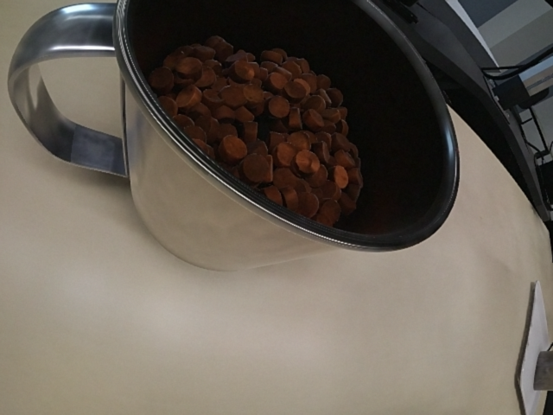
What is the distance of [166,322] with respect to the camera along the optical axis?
8.9 cm

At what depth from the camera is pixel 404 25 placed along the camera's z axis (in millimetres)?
199

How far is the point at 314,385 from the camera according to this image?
0.107 m

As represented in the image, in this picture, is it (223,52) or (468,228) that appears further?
(468,228)

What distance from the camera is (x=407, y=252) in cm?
15.7

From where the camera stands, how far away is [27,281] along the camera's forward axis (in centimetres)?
6.7

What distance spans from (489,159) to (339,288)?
34.2 centimetres

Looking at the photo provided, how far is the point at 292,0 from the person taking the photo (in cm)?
7.1

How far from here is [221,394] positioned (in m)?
0.089

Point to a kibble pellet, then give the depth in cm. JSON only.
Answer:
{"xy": [242, 73], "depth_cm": 7.2}

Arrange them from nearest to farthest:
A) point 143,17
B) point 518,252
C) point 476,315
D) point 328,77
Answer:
1. point 143,17
2. point 328,77
3. point 476,315
4. point 518,252

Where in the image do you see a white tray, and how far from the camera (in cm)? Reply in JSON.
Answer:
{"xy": [533, 328], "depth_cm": 28.0}

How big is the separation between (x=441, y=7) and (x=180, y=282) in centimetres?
63.0

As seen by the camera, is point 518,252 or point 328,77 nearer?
point 328,77

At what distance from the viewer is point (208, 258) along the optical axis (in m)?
0.074

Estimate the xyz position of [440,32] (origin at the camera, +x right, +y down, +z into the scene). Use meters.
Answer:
(0.216, -0.231, 0.264)

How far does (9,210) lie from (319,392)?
0.502ft

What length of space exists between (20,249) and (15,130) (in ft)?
0.168

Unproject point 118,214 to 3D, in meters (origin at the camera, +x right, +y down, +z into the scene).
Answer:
(-0.059, 0.003, 0.091)
